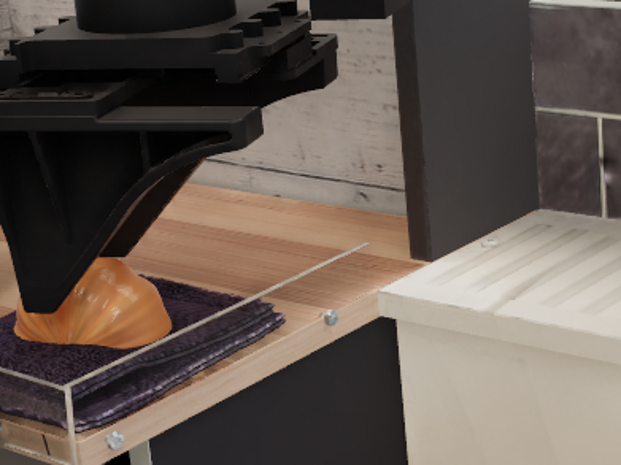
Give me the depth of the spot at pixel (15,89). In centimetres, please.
Roughly 61.2cm.
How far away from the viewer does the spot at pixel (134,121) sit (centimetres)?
Roughly 57.2cm.
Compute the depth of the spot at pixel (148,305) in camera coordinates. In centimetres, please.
Roughly 64.6cm.
